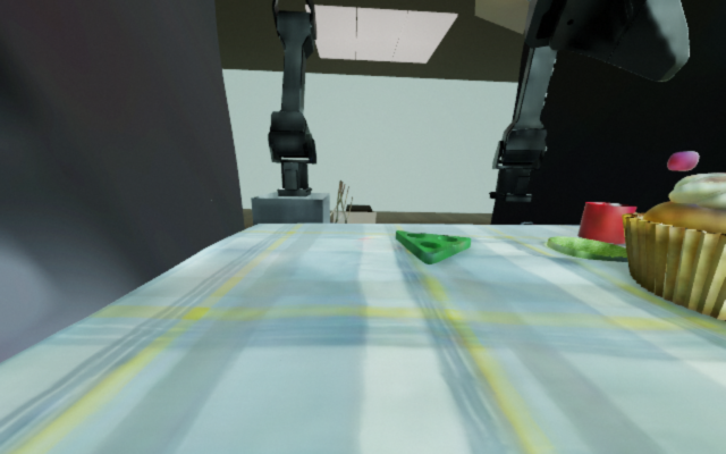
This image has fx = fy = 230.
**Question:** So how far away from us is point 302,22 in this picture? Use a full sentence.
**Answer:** In camera coordinates, point 302,22 has a depth of 47.8 cm.

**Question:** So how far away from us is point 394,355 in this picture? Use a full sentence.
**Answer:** In camera coordinates, point 394,355 has a depth of 6.3 cm.

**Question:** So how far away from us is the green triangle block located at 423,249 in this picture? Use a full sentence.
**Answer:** In camera coordinates, the green triangle block located at 423,249 has a depth of 13.4 cm.

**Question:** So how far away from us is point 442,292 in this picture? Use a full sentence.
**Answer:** In camera coordinates, point 442,292 has a depth of 9.3 cm.

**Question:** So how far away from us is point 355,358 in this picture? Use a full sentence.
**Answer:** In camera coordinates, point 355,358 has a depth of 6.1 cm.

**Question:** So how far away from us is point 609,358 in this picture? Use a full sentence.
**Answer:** In camera coordinates, point 609,358 has a depth of 6.3 cm.

